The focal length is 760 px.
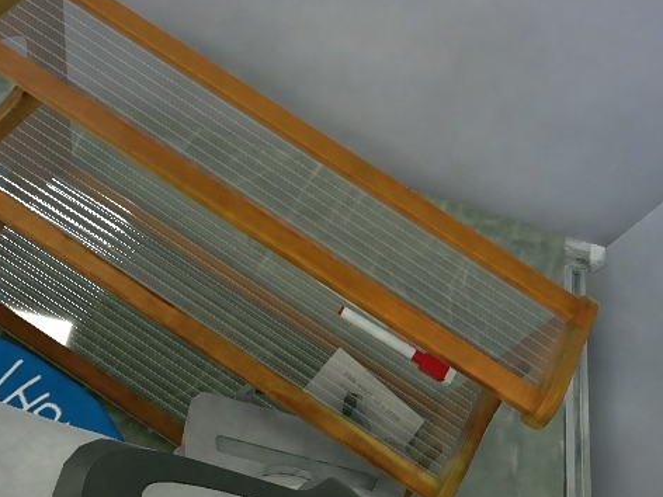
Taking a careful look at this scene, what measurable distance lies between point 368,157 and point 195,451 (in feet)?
1.396

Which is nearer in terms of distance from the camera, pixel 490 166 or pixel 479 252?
pixel 479 252

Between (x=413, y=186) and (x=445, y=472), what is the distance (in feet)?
1.378

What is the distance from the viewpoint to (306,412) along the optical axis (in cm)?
61.1

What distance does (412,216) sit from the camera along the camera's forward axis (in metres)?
0.562

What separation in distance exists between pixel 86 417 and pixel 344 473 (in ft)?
0.762

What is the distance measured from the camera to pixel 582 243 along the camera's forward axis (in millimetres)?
990

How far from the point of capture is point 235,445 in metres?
0.642

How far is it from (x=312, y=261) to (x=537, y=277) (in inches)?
6.72

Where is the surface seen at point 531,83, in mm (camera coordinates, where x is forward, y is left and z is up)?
(761, -200, 165)

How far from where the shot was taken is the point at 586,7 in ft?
2.200

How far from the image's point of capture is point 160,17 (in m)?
0.761

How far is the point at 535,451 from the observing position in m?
0.825

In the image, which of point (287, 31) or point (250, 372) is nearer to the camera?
point (250, 372)

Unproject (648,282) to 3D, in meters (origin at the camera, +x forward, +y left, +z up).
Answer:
(0.882, -0.366, -0.040)

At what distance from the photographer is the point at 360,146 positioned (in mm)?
894

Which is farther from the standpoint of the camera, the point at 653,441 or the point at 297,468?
the point at 653,441

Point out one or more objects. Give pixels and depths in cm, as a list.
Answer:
- white marker [409,353]: 65.4 cm
- brown wooden shelf rack [149,288]: 63.0 cm
